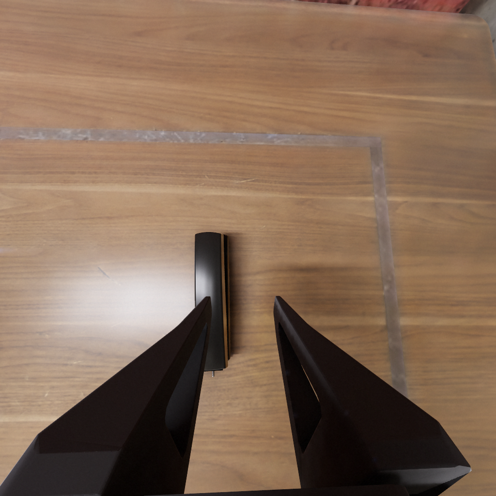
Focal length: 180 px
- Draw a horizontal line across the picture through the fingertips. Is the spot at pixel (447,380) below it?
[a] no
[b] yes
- b
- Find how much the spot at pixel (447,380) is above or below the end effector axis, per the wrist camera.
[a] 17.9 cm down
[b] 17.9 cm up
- a
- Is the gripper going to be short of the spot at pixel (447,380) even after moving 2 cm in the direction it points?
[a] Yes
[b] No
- a
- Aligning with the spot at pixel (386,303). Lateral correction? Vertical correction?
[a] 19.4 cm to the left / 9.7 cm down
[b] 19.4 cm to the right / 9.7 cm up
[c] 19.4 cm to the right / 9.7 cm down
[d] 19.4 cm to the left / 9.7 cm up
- c
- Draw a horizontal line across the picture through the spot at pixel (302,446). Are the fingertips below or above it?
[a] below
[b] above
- b
